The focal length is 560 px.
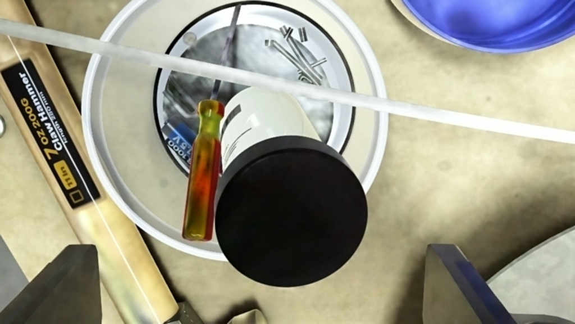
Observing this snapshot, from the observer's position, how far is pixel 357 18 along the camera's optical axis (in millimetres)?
269

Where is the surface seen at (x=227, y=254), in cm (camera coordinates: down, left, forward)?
(2.9, 1.9, 17.7)

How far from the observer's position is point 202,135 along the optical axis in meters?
0.235

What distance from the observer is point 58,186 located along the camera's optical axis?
0.267 meters

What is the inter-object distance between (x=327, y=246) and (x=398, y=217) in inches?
4.67

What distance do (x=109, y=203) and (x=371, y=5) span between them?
15.8 cm

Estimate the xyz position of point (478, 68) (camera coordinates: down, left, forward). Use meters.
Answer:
(-0.045, -0.093, 0.273)

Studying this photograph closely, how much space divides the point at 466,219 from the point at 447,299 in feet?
0.626

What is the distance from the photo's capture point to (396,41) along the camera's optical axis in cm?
27.1

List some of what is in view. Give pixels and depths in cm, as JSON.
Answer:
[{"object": "metal clips", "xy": [309, 68], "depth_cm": 26.6}, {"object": "small battery", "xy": [181, 145], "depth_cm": 26.9}, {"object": "white stick", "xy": [140, 55], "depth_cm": 21.0}]

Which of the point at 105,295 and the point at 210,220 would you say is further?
the point at 105,295

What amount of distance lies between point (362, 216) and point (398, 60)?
0.119 metres

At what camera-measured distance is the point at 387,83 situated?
0.903 feet

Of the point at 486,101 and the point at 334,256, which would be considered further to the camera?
the point at 486,101

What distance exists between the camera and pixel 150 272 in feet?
0.921

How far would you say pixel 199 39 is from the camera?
0.267 meters

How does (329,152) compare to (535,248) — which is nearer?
(329,152)

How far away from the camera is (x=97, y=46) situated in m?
0.210
